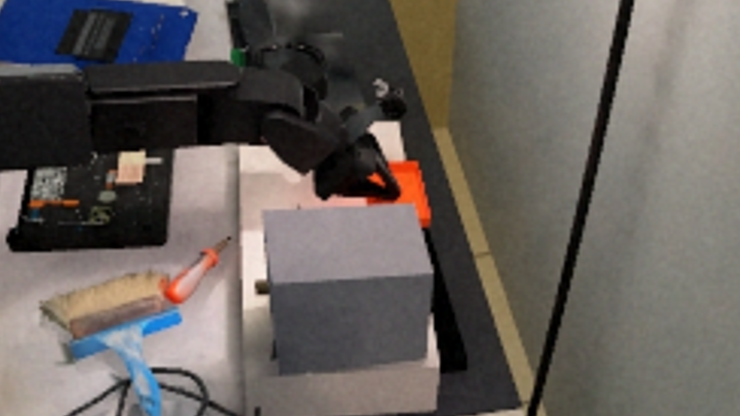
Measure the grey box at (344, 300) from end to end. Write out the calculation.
True size: about 16.0 cm
Endpoints: (339, 207), (349, 367)
Size in pixels = sqrt((349 - 339)^2 + (367 - 207)^2) = 160 px
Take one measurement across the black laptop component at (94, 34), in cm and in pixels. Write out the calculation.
True size: about 8.2 cm
Endpoints: (64, 30), (124, 39)
Size in pixels = sqrt((124 - 64)^2 + (39 - 30)^2) = 61 px
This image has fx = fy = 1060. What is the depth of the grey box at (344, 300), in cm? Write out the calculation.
Depth = focal length * true size / size in pixels = 1060 * 16.0 / 160 = 106.0 cm
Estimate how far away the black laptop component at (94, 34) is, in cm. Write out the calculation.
Depth = focal length * true size / size in pixels = 1060 * 8.2 / 61 = 142.5 cm
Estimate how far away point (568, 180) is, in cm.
127.7
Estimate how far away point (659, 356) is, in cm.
106.6
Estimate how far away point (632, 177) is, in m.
1.075
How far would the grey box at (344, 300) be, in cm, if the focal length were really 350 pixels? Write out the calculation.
Depth = focal length * true size / size in pixels = 350 * 16.0 / 160 = 35.0 cm
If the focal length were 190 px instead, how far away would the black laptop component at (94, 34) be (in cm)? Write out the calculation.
Depth = focal length * true size / size in pixels = 190 * 8.2 / 61 = 25.5 cm
